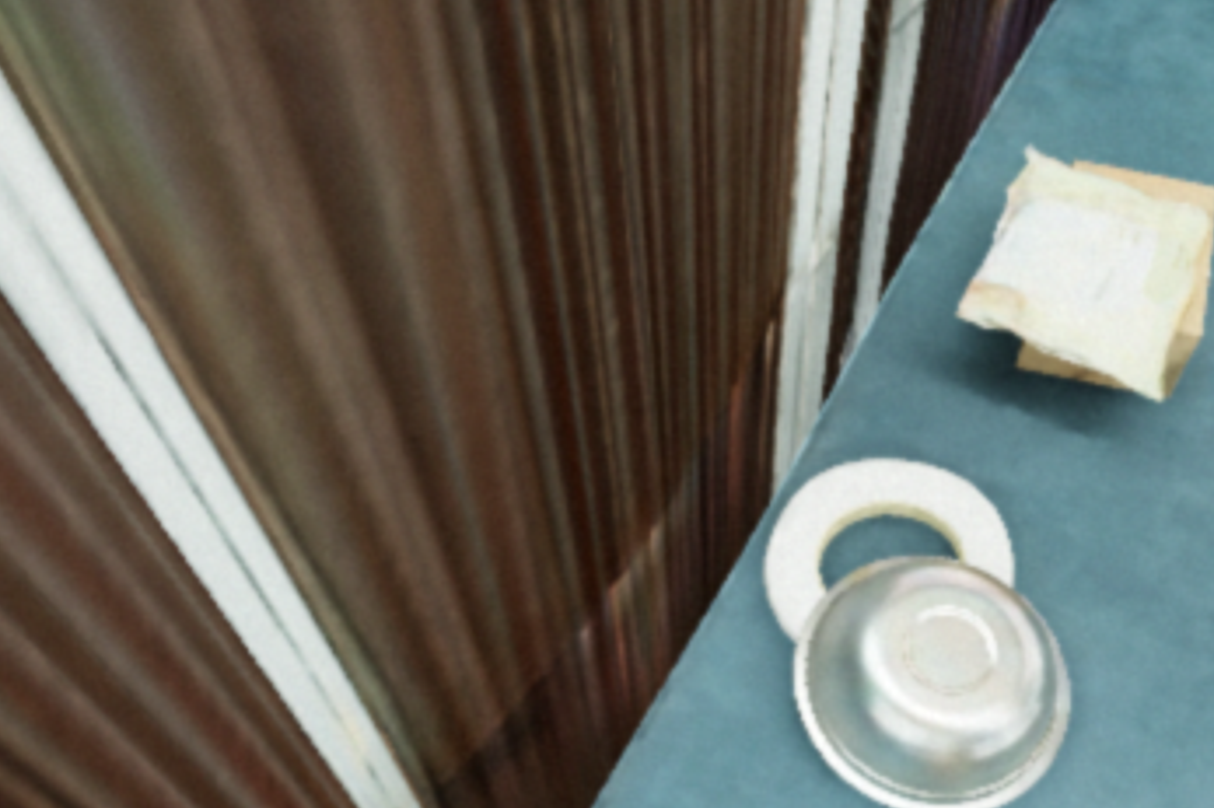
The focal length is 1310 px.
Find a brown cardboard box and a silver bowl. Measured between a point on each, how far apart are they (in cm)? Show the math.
Brown cardboard box: at (1187, 341), depth ≈ 68.1 cm
Silver bowl: at (925, 638), depth ≈ 59.5 cm
Difference in the image plane ≈ 21.5 cm
Depth difference = 68.1 − 59.5 = 8.6 cm
Straight-line distance = √(difference in the image plane² + depth difference²) = √(21.5² + 8.6²) = 23.2 cm
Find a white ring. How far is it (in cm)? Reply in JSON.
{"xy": [795, 599], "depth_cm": 65.4}
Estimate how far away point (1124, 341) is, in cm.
66.1
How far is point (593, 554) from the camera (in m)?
0.743
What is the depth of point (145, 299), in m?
0.420
